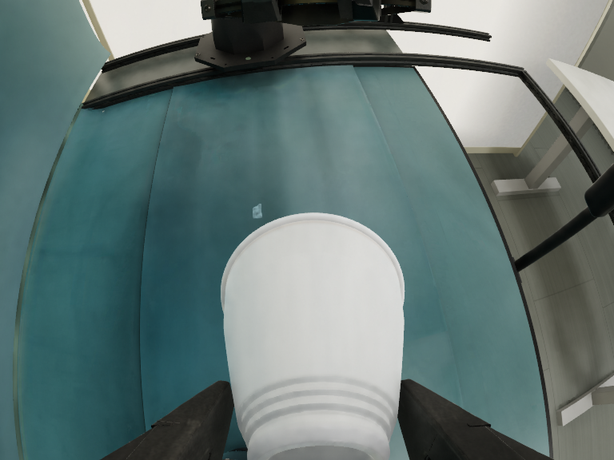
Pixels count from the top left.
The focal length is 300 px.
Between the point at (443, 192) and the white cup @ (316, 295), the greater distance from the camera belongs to the point at (443, 192).
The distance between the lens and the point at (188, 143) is 42.0 centimeters.
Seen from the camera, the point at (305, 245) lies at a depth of 10.0 centimeters.
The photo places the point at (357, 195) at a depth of 37.2 centimeters.
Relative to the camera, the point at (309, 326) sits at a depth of 7.2 centimeters.
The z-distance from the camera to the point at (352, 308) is 7.9 centimeters.
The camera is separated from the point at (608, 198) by 16.3 centimeters.
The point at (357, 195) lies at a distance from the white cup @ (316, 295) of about 30.4 centimeters.
